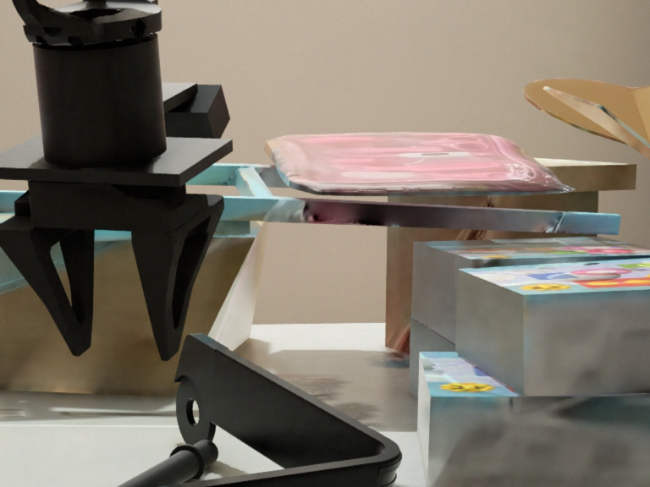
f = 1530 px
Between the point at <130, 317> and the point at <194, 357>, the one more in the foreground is the point at <194, 357>.
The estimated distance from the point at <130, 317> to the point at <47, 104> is 37.1 cm.
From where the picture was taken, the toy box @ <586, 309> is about 81.9 cm away.
